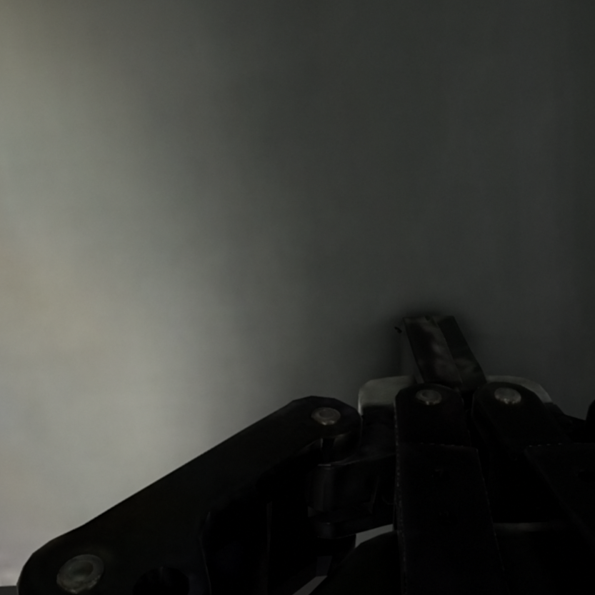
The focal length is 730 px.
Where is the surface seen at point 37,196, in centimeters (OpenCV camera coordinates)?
(-5.6, -2.2, 15.9)

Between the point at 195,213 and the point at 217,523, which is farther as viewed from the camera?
the point at 195,213

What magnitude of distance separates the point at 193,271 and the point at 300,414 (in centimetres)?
5.6

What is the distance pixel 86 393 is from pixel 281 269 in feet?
0.177

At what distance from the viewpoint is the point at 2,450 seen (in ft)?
0.574

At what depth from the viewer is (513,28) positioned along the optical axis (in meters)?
0.154

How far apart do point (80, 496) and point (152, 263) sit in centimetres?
6.1

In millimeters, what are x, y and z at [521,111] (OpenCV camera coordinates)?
(49, -41, 159)

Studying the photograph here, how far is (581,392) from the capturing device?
0.584 feet

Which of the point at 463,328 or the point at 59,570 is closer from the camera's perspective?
the point at 59,570

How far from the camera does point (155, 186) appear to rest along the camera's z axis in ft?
0.524

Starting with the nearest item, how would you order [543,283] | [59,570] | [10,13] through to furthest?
[59,570]
[10,13]
[543,283]

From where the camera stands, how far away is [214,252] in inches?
6.47

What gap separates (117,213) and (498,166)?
8.5 centimetres

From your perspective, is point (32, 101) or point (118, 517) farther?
point (32, 101)

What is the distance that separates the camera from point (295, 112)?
0.157 meters

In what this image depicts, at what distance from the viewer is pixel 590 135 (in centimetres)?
16.1

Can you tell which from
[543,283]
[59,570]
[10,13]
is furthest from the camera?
[543,283]

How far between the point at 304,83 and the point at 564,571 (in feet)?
0.353

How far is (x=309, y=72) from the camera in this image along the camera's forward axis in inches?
6.09

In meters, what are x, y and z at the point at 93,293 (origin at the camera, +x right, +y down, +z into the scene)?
(-0.046, -0.001, 0.166)

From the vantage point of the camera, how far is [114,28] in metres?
0.151

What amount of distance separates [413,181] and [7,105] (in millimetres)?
88
